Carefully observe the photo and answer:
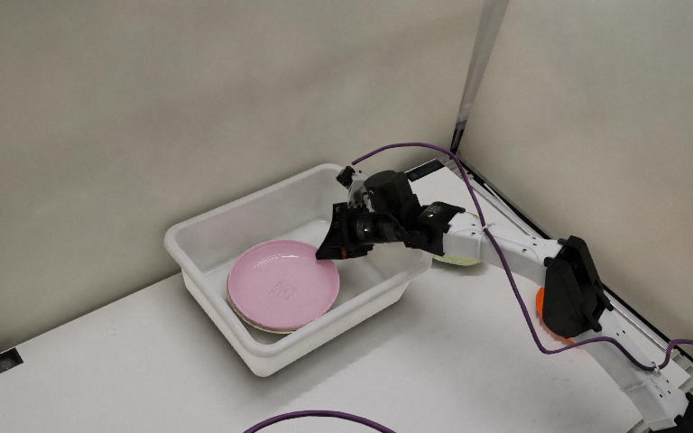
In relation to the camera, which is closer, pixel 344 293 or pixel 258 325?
pixel 258 325

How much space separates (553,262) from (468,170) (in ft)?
2.379

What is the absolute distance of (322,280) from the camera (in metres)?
1.360

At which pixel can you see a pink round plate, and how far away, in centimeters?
(285,295), 133.5 centimeters

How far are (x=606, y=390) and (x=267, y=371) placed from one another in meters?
0.614

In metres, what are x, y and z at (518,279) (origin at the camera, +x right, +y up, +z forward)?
(0.348, -0.127, 1.493)

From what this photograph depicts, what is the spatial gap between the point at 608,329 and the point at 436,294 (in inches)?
15.37

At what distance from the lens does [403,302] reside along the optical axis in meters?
1.405

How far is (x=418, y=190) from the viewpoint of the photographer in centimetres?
163.6

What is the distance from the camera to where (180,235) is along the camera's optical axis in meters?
1.285

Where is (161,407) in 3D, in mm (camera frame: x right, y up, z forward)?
(-294, -305, 1178)

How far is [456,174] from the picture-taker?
171.4cm

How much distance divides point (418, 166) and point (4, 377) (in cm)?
95.5

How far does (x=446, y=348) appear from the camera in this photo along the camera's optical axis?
134.4 cm

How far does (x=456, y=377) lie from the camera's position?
1.303 meters

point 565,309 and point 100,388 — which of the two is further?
point 100,388

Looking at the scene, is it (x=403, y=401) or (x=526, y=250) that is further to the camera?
(x=403, y=401)

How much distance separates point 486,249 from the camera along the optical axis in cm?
115.0
